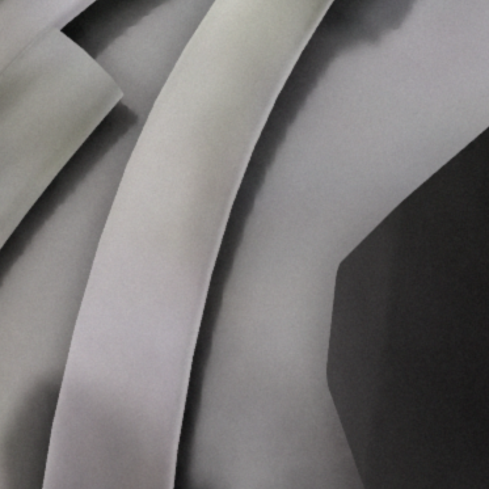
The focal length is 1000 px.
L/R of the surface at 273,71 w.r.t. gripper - Right
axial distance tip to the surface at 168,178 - 0.7 inches
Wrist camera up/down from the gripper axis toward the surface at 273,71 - Up
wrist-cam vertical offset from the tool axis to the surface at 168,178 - 0.2 inches up
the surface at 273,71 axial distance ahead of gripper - 1.0 inches
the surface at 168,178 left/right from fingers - 0.2 inches to the right
